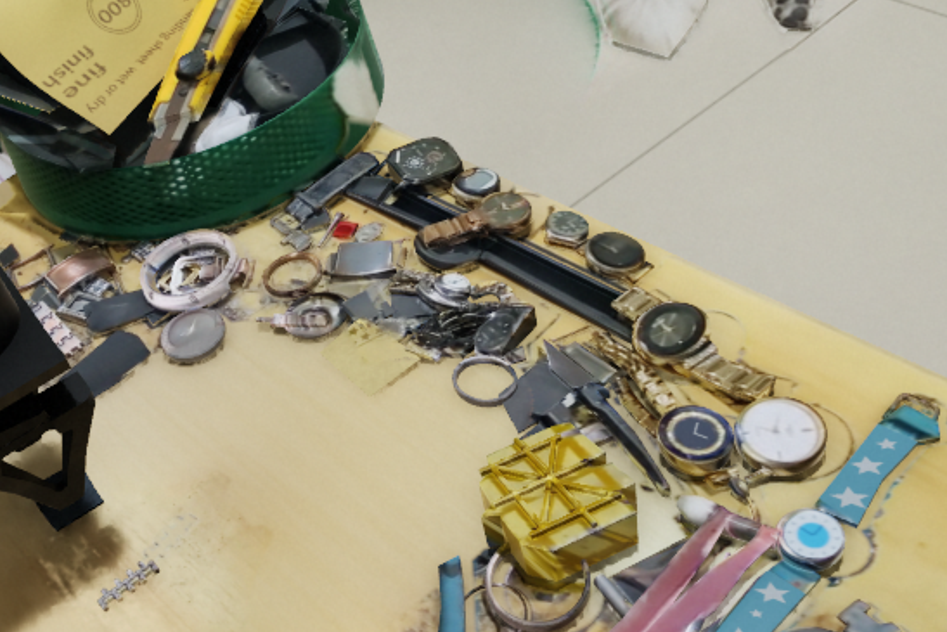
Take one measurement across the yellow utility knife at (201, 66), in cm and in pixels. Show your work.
Physical size ≈ 3.5 cm
Opposite edges: (174, 51), (220, 76)
Size in the image = √((220 - 174)² + (76 - 51)²) = 52 px
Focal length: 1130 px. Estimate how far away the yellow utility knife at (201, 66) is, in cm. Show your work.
Distance = focal length × physical size / size in the image = 1130 × 3.5 / 52 = 76.1 cm
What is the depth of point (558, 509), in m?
0.49
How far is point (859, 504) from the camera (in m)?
0.49
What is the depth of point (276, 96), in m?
0.74
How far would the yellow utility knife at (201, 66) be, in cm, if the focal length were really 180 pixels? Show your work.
Distance = focal length × physical size / size in the image = 180 × 3.5 / 52 = 12.1 cm
